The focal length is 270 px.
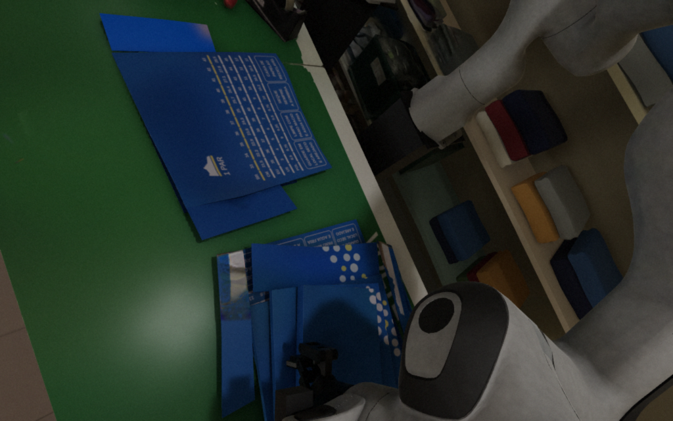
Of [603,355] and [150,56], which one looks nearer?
[603,355]

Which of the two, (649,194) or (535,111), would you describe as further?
(535,111)

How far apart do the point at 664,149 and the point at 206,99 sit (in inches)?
23.02

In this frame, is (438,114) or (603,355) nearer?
(603,355)

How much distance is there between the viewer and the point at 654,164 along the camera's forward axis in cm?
18.9

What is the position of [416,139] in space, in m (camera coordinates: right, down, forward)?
(0.209, -0.187, 0.710)

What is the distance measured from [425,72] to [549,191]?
0.915 m

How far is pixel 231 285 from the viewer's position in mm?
399

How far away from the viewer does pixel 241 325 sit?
39.1cm

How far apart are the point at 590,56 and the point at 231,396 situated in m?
0.792

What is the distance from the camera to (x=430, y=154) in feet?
4.412

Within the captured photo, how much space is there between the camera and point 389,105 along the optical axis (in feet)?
4.828

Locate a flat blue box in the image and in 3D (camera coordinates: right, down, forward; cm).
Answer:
(196, 116), at (-24.8, -16.8, 48.2)

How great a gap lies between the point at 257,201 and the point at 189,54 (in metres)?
0.316

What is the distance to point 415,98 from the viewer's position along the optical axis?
2.345 feet

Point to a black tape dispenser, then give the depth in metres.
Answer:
(278, 16), 0.649 metres

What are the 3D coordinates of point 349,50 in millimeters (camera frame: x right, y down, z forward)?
(74, -922, 1561)

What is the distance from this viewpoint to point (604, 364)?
0.217 m

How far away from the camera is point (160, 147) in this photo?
1.390ft
